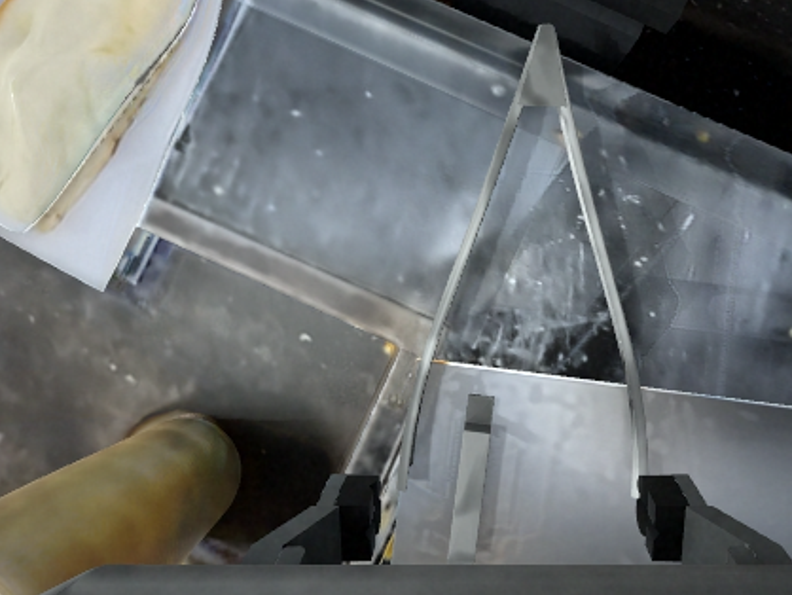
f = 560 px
Q: how far are the fingertips from the white paper sheet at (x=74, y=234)?
Answer: 12.8 inches.
Distance from the end of the fingers to the opened pale roll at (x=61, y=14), please.
Answer: 14.5 inches.
Teleop check — nudging the hand 2 inches forward, would it still be short of point (x=105, y=459)? (Y/N)
Answer: Y.
For the fingertips to meet point (x=127, y=493), what sideways, vertical and forward/back shift is required?
Answer: Left by 7.1 inches / down by 2.5 inches / forward by 3.4 inches.
Am I to the right of point (x=105, y=459), meaning I should slide left? (Y/N)
Answer: Y.
